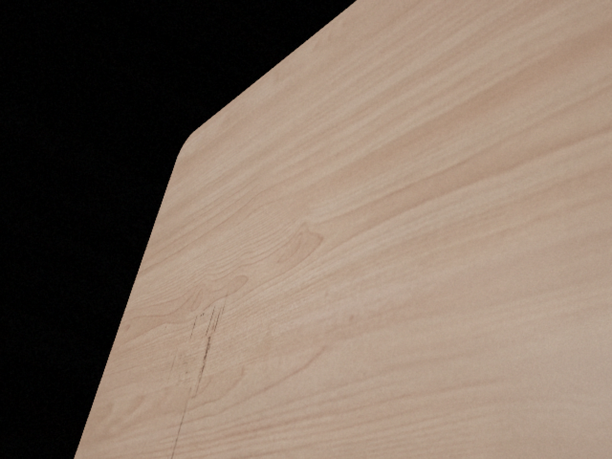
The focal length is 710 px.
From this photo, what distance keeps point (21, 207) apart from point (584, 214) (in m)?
1.46

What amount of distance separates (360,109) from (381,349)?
153mm

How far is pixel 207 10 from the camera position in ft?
5.18

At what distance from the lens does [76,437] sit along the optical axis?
1.51 m

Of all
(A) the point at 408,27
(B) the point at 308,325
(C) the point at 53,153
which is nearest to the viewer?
(B) the point at 308,325

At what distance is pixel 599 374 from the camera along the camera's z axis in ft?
0.65

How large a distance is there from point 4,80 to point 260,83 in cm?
125.4

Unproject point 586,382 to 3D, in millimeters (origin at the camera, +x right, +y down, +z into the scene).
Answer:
(79, 43, 200)

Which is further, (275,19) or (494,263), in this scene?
(275,19)

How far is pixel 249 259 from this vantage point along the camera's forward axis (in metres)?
0.41

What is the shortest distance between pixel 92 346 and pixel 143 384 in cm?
118.2

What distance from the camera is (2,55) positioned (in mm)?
1585

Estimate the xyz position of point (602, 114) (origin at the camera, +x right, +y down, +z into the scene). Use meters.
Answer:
(0.100, -0.039, 0.240)

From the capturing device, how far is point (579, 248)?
0.22 meters

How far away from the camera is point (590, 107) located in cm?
24.6

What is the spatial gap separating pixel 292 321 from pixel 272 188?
0.370 ft

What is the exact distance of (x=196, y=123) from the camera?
1.84 metres

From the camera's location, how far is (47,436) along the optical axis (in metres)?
1.49

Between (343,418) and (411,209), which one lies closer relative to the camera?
(343,418)

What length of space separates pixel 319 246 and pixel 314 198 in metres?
0.04

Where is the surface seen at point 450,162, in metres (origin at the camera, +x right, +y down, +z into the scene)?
(0.060, -0.028, 0.297)

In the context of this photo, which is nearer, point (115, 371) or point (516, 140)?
point (516, 140)

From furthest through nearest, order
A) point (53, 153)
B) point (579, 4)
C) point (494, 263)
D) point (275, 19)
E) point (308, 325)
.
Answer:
point (275, 19)
point (53, 153)
point (308, 325)
point (579, 4)
point (494, 263)
